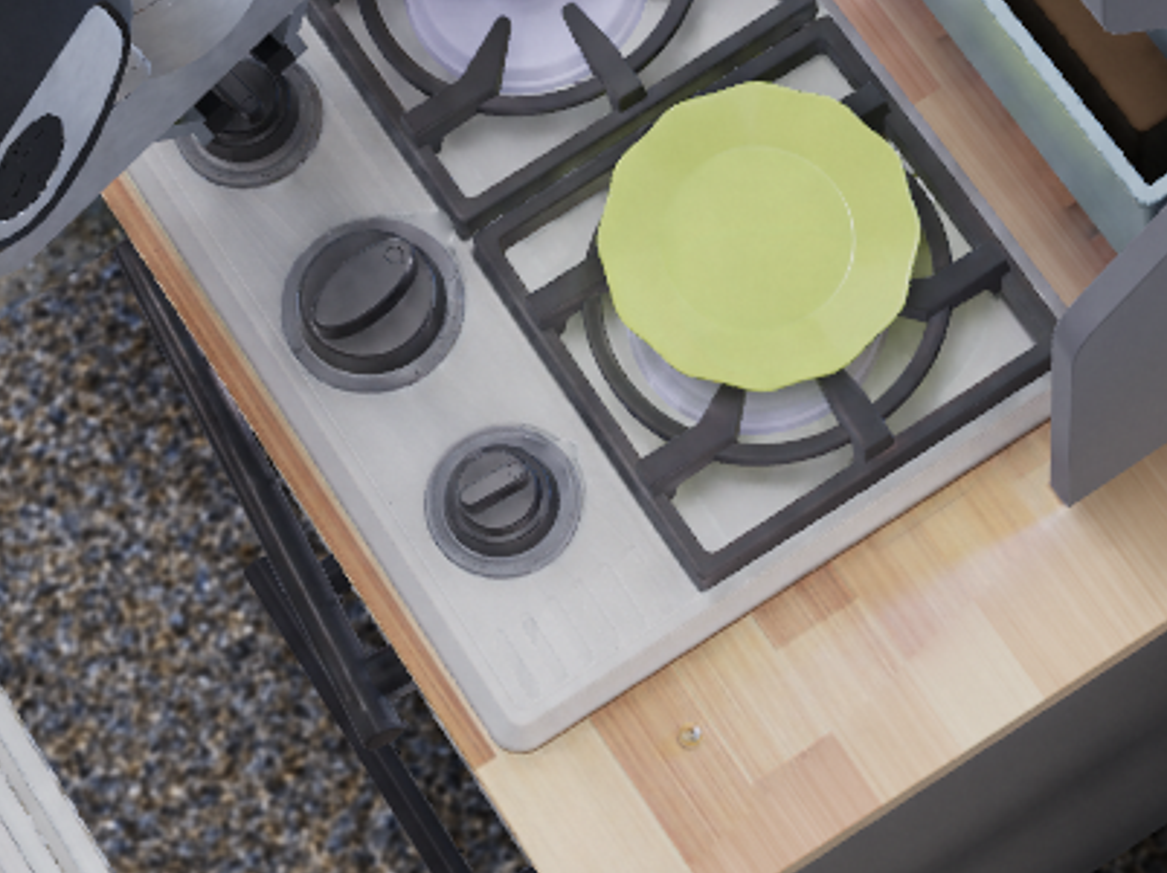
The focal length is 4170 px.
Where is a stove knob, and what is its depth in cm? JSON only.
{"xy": [393, 282], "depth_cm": 130.7}
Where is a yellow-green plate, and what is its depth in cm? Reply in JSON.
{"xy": [759, 288], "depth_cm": 128.5}
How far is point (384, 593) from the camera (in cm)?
130.4
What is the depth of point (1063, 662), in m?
1.259
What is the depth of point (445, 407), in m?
1.312
